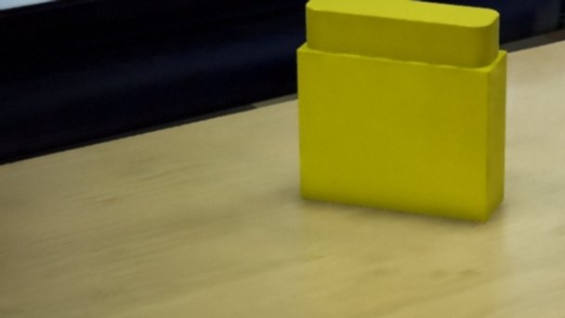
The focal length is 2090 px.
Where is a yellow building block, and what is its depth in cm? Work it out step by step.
Position in the image: (361, 122)
Edge pixels: (298, 108), (505, 112)
Span in pixels = √((505 − 298)² + (112 − 108)²) = 207 px
Real span ≈ 9.9 cm
Distance from the camera = focal length × real span / span in pixels = 2090 × 9.9 / 207 = 100.0 cm
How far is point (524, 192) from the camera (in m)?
1.03
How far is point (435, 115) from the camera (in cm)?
98.0
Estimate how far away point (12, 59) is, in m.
1.17
